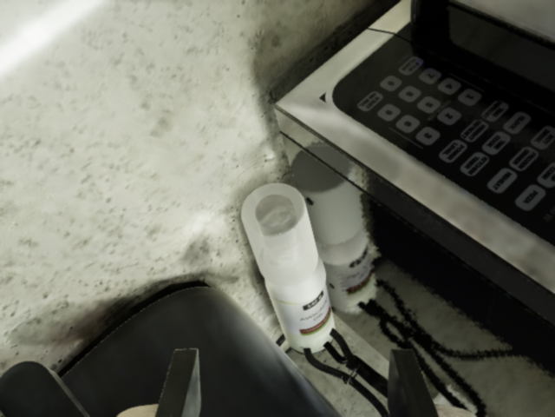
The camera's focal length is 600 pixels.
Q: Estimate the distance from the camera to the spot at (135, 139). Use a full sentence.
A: Measured from the camera, the spot at (135, 139) is 36.3 cm away.
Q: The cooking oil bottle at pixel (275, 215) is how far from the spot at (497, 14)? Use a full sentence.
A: Measured point to point, the spot at (497, 14) and the cooking oil bottle at pixel (275, 215) are 20.5 cm apart.
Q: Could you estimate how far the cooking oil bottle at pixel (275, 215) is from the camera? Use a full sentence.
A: The camera is separated from the cooking oil bottle at pixel (275, 215) by 45.1 cm.
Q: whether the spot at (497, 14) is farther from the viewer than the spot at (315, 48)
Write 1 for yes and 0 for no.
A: 0
